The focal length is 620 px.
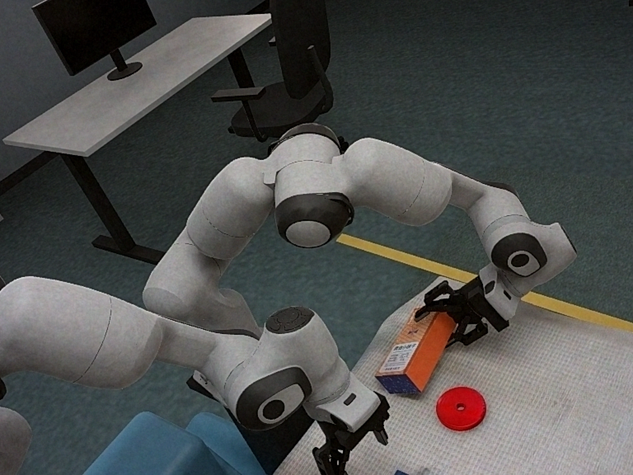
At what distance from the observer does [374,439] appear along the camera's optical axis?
1.181 m

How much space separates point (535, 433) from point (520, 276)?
0.281 meters

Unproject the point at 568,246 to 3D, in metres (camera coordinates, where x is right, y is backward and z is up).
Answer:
(0.453, -1.096, -0.015)

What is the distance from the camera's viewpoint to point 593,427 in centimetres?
106.7

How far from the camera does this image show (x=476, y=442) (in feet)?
3.654

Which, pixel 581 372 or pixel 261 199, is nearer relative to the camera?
pixel 261 199

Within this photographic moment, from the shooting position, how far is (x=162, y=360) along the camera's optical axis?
892mm

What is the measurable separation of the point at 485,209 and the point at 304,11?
6.299ft

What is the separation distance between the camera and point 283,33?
2626 millimetres

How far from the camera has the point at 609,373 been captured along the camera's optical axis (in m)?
1.139

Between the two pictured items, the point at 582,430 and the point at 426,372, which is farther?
the point at 426,372

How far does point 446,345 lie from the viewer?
4.172 feet

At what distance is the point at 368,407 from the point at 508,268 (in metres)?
0.377

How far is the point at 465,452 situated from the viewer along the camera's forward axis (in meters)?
1.106

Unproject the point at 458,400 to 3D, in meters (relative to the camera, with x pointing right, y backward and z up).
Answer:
(0.273, -1.177, -0.312)

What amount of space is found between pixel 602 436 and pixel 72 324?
2.875 ft

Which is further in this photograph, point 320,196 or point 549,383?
point 549,383
